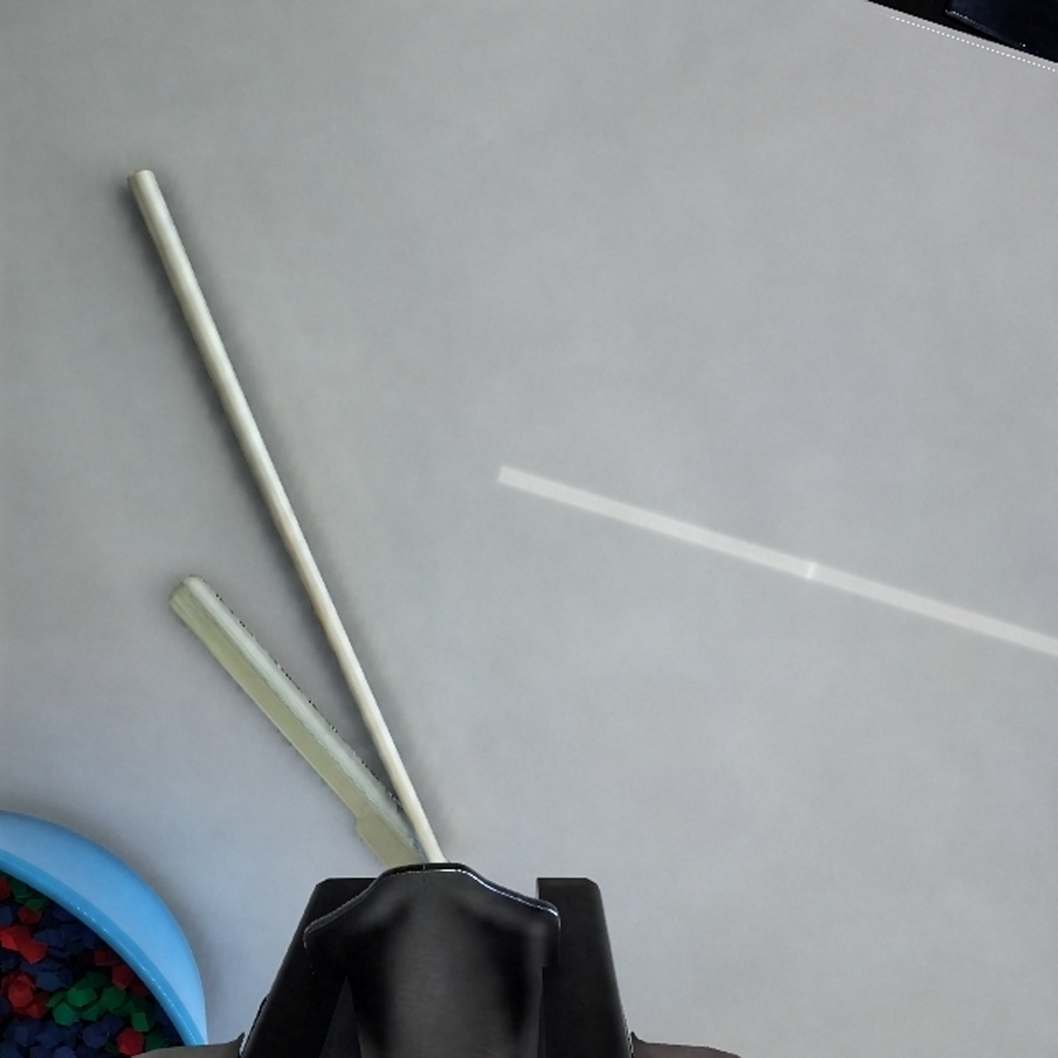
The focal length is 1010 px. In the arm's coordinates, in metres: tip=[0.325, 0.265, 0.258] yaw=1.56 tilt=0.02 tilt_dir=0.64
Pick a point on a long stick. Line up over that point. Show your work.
Long stick: at (329, 624)
Where the gripper would land: (495, 624)
Gap right in the picture ≈ -0.045 m
Gap up in the picture ≈ 0.002 m
Picture right, in the arm's axes = (cos(yaw), sin(yaw)) = (cos(1.56), sin(1.56)) = (0.011, 1.000)
Picture up, in the arm's axes = (-sin(yaw), cos(yaw)) = (-1.000, 0.011)
Move = gap right × picture right + gap up × picture up = -0.045 × (0.011, 1.000) + 0.002 × (-1.000, 0.011) = (-0.002, -0.045) m
Goal = tip + move = (0.325, 0.265) + (-0.002, -0.045) = (0.323, 0.220) m
Distance to move = √((-0.002)² + (-0.045)²) = 0.045 m
Lined up to begin with (within 0.02 m)? 0.045 ≥ 0.02, so no
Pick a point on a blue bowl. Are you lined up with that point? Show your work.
Blue bowl: at (133, 931)
Where the gripper would land: (495, 624)
Gap right in the picture ≈ -0.083 m
Gap up in the picture ≈ -0.061 m
Picture right, in the arm's axes = (cos(yaw), sin(yaw)) = (cos(1.56), sin(1.56)) = (0.011, 1.000)
Picture up, in the arm's axes = (-sin(yaw), cos(yaw)) = (-1.000, 0.011)
Move = gap right × picture right + gap up × picture up = -0.083 × (0.011, 1.000) + (-0.061) × (-1.000, 0.011) = (0.060, -0.084) m
Goal = tip + move = (0.325, 0.265) + (0.060, -0.084) = (0.385, 0.181) m
Distance to move = √(0.060² + (-0.084)²) = 0.103 m
Lined up (within 0.02 m)? 0.103 ≥ 0.02, so no
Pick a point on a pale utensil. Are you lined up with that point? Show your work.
Pale utensil: at (204, 622)
Where the gripper would land: (495, 624)
Gap right in the picture ≈ -0.080 m
Gap up in the picture ≈ 0.001 m
Picture right, in the arm's axes = (cos(yaw), sin(yaw)) = (cos(1.56), sin(1.56)) = (0.011, 1.000)
Picture up, in the arm's axes = (-sin(yaw), cos(yaw)) = (-1.000, 0.011)
Move = gap right × picture right + gap up × picture up = -0.080 × (0.011, 1.000) + 0.001 × (-1.000, 0.011) = (-0.002, -0.080) m
Goal = tip + move = (0.325, 0.265) + (-0.002, -0.080) = (0.323, 0.185) m
Distance to move = √((-0.002)² + (-0.080)²) = 0.080 m
Lined up (within 0.02 m)? 0.080 ≥ 0.02, so no
